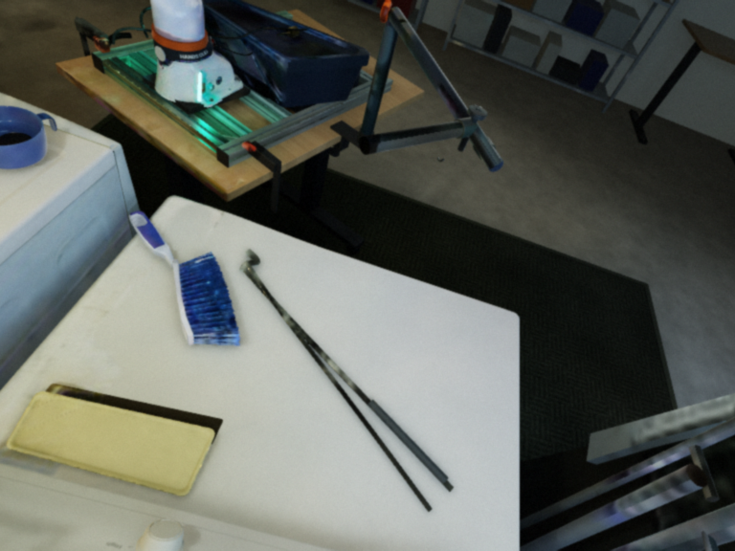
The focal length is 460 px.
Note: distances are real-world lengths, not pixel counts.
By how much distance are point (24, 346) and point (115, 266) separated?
0.672 feet

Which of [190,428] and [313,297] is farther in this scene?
[313,297]

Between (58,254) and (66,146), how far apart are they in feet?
0.620

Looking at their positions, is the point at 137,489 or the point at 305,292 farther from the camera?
the point at 305,292

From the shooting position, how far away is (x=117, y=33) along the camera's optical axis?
1311mm

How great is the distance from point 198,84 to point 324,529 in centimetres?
105.9

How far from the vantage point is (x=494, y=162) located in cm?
72.5

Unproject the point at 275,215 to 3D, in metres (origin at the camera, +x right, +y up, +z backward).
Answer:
(-0.445, 0.293, -2.289)

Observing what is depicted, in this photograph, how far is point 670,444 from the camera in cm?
85.7

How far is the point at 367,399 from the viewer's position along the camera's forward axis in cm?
74.8

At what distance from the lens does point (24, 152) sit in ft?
2.519

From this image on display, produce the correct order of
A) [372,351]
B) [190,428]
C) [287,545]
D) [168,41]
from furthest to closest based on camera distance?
[168,41]
[372,351]
[190,428]
[287,545]

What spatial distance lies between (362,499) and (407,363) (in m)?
0.241

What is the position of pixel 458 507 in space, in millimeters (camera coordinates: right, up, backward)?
(138, -349, -677)

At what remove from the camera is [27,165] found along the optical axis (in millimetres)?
790

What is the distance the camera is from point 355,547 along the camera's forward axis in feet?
2.027

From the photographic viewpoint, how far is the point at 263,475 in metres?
0.652
